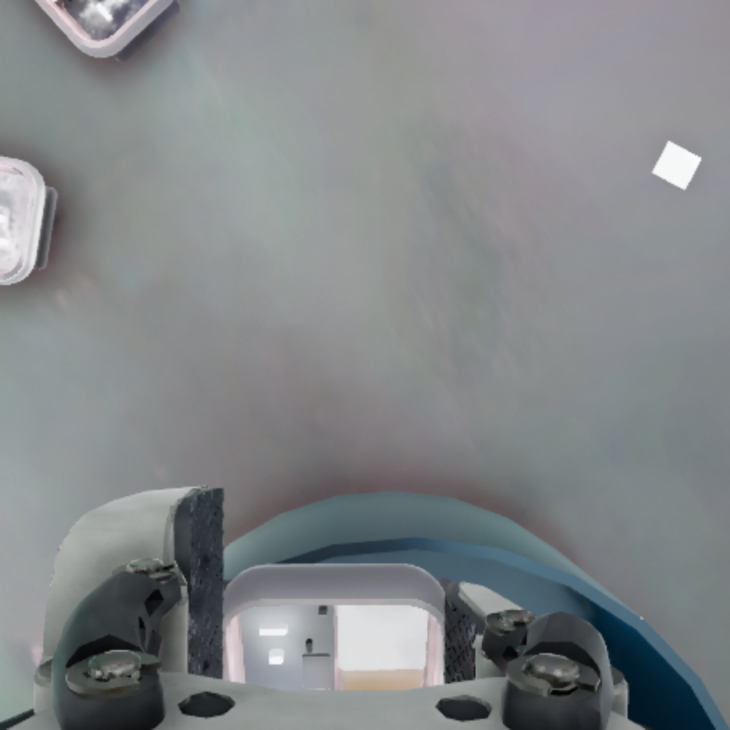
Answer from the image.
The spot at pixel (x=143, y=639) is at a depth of nine centimetres.
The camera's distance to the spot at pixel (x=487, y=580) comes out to twenty-six centimetres.
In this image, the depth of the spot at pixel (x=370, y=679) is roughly sixteen centimetres.
